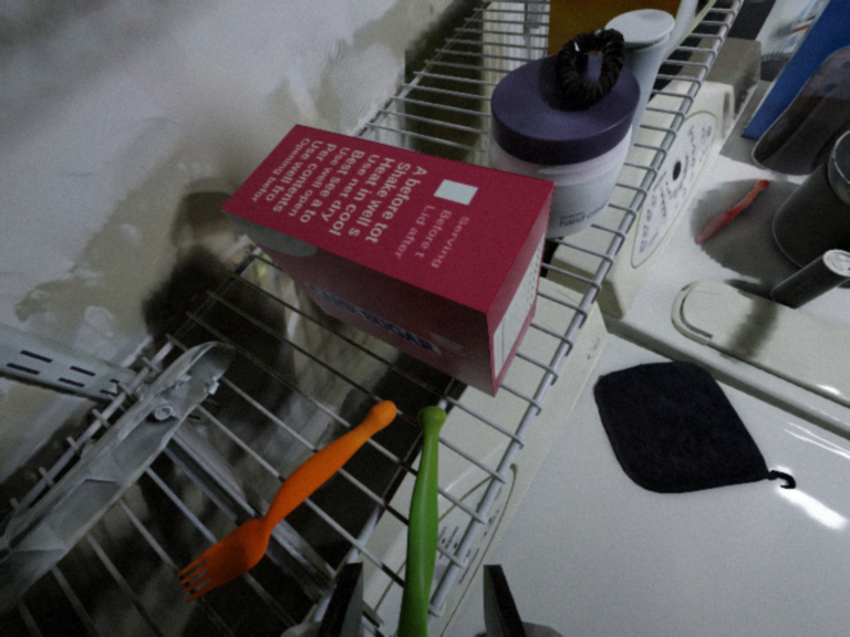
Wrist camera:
Fingertips to the black pot holder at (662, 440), what's the distance in mm?
447mm.
Say how far the tool tip is from the point at (556, 449). Answer in mm.
402mm.
Quick check: fingertips to the point at (204, 187), along the approach axis, how far in mm?
155mm.
Where does the point at (201, 451) sit relative to the end effector, in its frame, along all three axes in mm?
Left: 171mm, up: 11mm, forward: 132mm.
